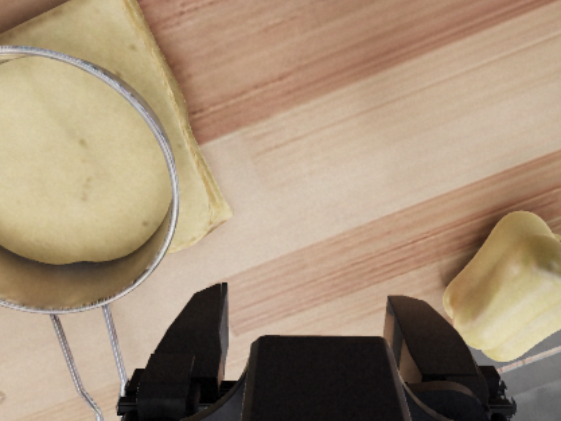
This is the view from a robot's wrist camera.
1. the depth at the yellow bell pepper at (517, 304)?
8.4 inches
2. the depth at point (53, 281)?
8.8 inches
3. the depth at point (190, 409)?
5.0 inches
